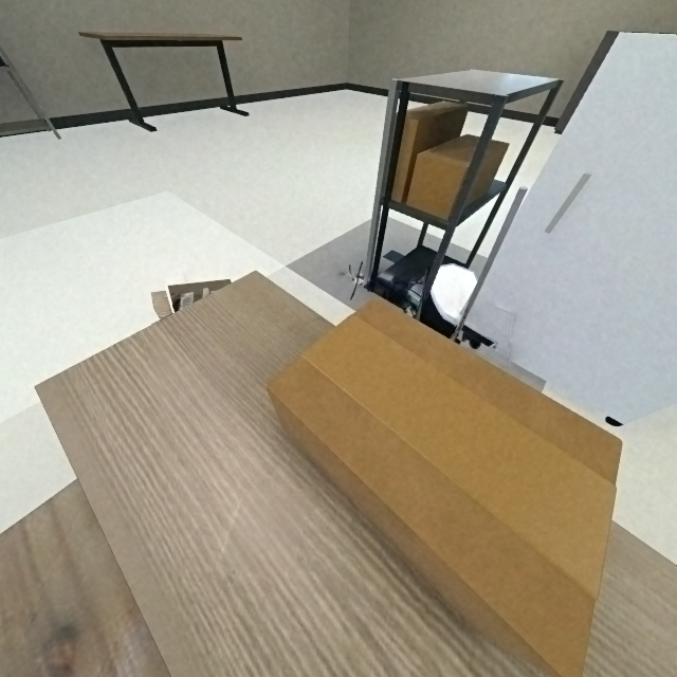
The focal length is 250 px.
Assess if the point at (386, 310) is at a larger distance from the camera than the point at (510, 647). Yep
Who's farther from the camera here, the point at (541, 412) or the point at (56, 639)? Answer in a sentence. Of the point at (541, 412) and the point at (56, 639), the camera is farther from the point at (56, 639).
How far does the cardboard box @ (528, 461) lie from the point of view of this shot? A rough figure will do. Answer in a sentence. The estimated depth of the cardboard box @ (528, 461) from the camera is 11 cm.
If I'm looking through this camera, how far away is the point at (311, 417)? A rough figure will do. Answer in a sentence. The camera's distance to the point at (311, 417) comes out to 12 cm.
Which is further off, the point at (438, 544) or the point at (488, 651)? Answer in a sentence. Of the point at (438, 544) and the point at (488, 651), the more remote from the camera is the point at (488, 651).
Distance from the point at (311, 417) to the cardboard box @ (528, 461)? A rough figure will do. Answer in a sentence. The cardboard box @ (528, 461) and the point at (311, 417) are 10 cm apart.
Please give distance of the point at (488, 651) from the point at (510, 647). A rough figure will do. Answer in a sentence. The distance from the point at (488, 651) to the point at (510, 647) is 4 cm.
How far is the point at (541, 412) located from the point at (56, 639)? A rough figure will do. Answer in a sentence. The point at (541, 412) and the point at (56, 639) are 39 cm apart.
